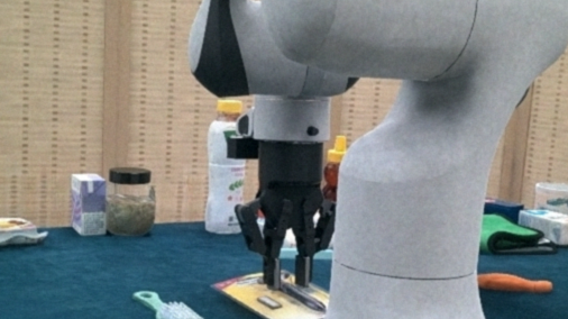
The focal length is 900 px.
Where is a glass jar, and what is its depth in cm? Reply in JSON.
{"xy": [130, 219], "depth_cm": 139.3}
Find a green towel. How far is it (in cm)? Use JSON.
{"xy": [501, 235], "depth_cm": 144.2}
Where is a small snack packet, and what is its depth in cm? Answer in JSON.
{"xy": [2, 234], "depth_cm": 128.1}
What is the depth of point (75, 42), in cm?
198.5
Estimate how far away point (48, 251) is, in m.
1.288
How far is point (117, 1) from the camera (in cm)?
200.7
